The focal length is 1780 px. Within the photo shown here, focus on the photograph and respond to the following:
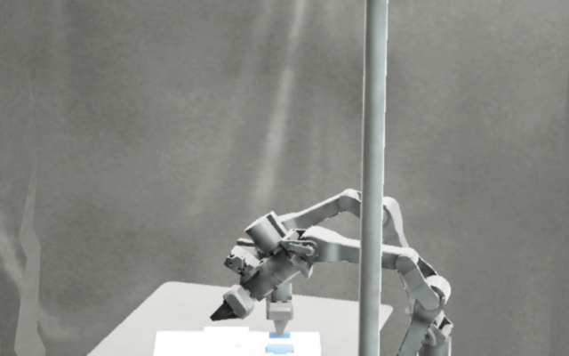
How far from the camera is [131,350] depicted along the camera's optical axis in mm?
4121

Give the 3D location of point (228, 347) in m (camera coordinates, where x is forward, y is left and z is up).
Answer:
(4.088, 0.130, -0.389)

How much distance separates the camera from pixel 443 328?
13.161 ft

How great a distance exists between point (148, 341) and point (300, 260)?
808 mm

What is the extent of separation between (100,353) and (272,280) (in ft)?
2.47

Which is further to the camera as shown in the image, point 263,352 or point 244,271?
point 263,352

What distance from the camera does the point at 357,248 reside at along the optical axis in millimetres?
3437

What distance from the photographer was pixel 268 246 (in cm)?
347.2

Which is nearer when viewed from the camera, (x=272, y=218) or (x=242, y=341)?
(x=272, y=218)

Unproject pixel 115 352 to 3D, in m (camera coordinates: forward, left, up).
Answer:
(4.105, 0.390, -0.403)

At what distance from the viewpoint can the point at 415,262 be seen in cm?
342.5

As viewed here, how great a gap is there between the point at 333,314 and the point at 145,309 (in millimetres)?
463

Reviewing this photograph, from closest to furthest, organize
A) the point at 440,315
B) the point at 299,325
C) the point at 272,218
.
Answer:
1. the point at 272,218
2. the point at 440,315
3. the point at 299,325

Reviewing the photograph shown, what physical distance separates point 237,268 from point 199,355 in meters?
0.62

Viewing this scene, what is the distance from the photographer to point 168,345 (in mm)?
4133

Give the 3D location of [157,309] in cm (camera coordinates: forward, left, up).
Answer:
(437.7, 31.1, -32.2)

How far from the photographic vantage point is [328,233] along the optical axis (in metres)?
3.47

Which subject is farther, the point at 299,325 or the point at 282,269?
the point at 299,325

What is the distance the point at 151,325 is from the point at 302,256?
3.012 ft

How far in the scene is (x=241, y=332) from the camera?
417.9 cm

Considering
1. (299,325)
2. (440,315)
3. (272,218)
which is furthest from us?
(299,325)

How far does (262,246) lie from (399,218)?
58.2cm

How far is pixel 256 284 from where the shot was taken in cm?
350.2
